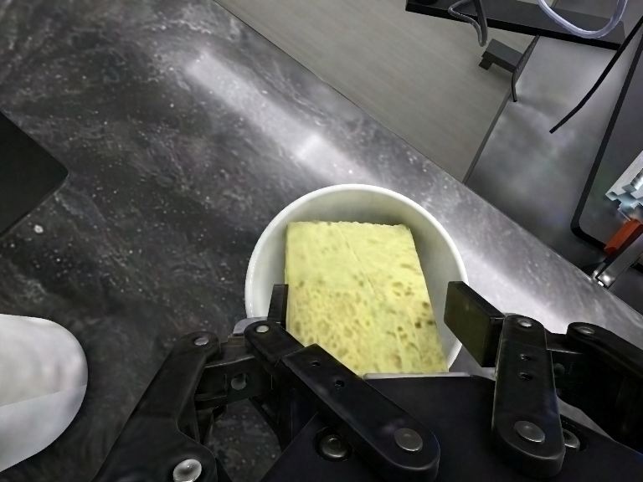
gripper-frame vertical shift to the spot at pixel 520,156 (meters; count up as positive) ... +0.061
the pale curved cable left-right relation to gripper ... right
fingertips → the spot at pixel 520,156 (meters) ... 0.313
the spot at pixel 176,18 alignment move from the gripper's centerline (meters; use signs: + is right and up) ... -0.125, +0.171
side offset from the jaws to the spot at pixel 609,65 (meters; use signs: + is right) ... +0.261
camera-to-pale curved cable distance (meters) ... 0.253
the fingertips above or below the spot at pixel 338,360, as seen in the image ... above
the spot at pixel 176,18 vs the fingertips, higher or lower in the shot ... higher
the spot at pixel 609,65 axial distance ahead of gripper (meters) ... 0.171
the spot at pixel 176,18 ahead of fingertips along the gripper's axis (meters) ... 0.172
